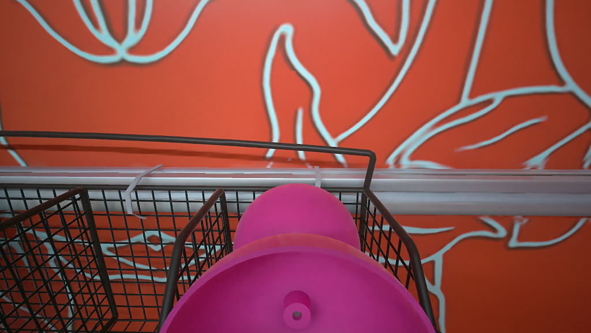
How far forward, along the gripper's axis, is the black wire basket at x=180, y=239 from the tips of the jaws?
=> 0.042 m
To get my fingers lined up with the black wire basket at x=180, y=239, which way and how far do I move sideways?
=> 0.057 m to the left
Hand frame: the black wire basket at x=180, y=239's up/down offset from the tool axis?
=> 0.013 m up
